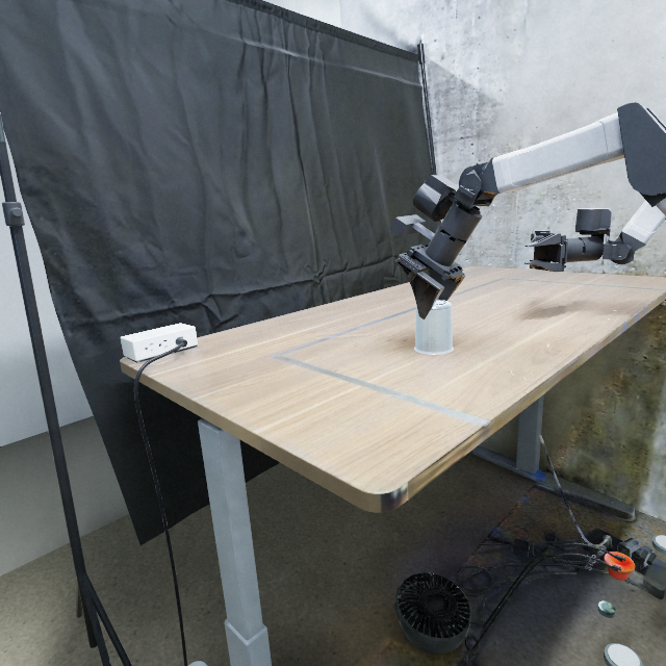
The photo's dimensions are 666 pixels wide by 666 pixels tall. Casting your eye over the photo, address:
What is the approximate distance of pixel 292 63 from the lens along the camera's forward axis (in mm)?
1392

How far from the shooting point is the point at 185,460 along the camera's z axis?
1.205 metres

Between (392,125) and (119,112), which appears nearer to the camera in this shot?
(119,112)

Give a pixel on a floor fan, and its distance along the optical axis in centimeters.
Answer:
(417,634), 120.5 centimeters

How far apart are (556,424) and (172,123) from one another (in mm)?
1724

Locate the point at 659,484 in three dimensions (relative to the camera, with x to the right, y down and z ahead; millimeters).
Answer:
(1154, 536, 1637)

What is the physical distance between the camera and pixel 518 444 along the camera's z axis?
1.932 m

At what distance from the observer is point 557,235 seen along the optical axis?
1020 millimetres

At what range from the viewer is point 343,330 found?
3.602 feet

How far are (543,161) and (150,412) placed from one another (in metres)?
0.979

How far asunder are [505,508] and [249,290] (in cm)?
128.4

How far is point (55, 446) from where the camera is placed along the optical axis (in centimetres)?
101.6

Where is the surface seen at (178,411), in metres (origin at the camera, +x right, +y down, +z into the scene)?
(-0.393, 0.200, 1.178)

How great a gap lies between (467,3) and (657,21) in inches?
26.49

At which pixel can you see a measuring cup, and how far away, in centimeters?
(435, 327), 87.7 centimeters

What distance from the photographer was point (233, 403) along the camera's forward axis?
724mm

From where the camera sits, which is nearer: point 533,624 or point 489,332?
point 489,332

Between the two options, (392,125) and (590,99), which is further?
(392,125)

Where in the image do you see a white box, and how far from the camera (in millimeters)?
(183,335), 1010 millimeters

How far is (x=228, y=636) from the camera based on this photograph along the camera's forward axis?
35.63 inches
